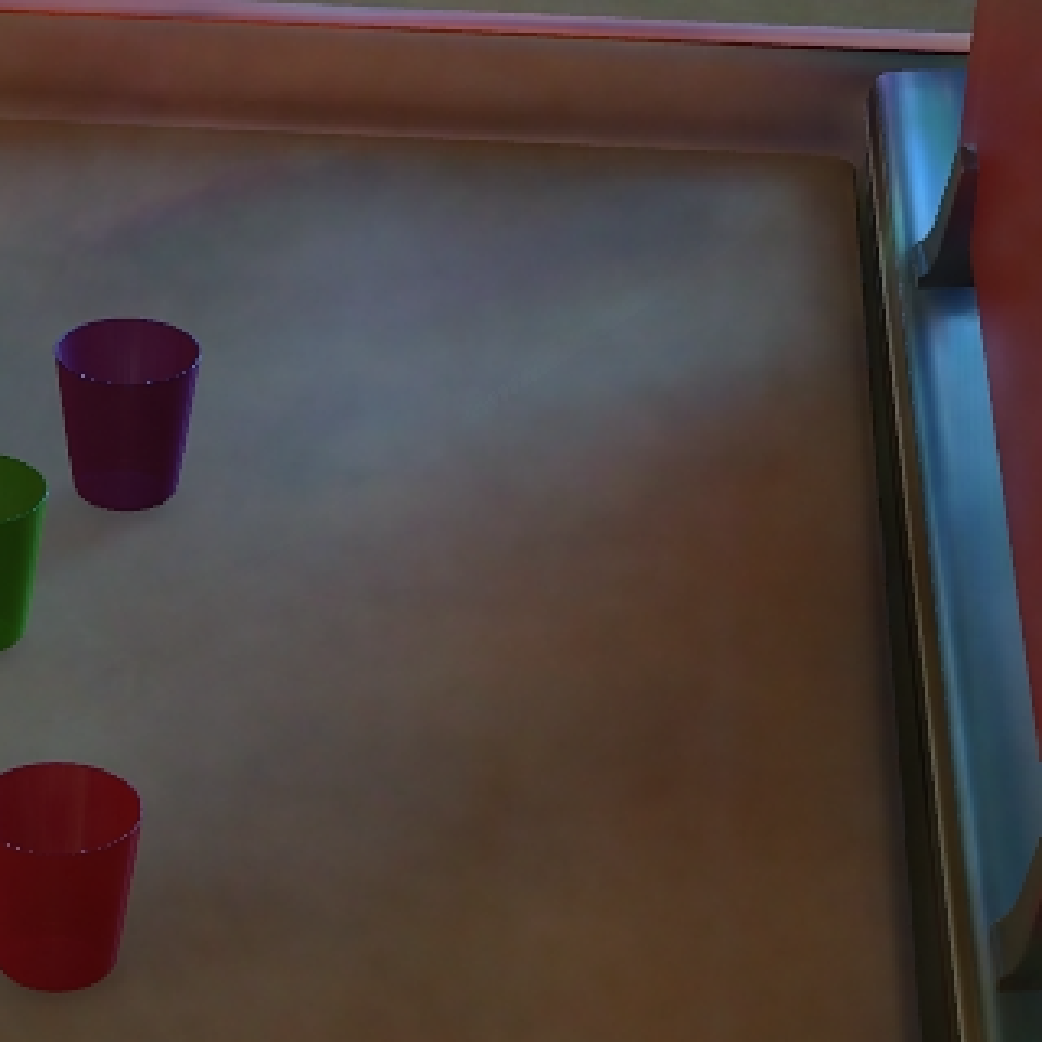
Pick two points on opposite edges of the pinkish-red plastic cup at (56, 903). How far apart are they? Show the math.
Real span ≈ 10.6 cm
Edges: (56, 761), (56, 993)
Span in the image = 993 − 761 = 232 px
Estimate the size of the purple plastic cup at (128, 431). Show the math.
Real span ≈ 10.6 cm
Edges: (128, 319), (128, 511)
Span in the image = 511 − 319 = 192 px
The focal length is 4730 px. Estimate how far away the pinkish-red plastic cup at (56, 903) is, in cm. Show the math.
Distance from the camera = focal length × real span ÷ span in the image = 4730 × 10.6 ÷ 232 = 216.1 cm
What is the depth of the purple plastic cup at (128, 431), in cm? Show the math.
Distance from the camera = focal length × real span ÷ span in the image = 4730 × 10.6 ÷ 192 = 261.1 cm
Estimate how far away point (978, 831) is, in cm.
217.2
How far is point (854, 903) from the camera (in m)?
2.215
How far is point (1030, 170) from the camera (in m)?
2.360
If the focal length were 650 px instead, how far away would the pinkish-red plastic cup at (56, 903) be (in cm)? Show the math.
Distance from the camera = focal length × real span ÷ span in the image = 650 × 10.6 ÷ 232 = 29.7 cm
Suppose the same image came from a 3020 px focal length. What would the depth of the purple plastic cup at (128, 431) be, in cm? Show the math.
Distance from the camera = focal length × real span ÷ span in the image = 3020 × 10.6 ÷ 192 = 166.7 cm
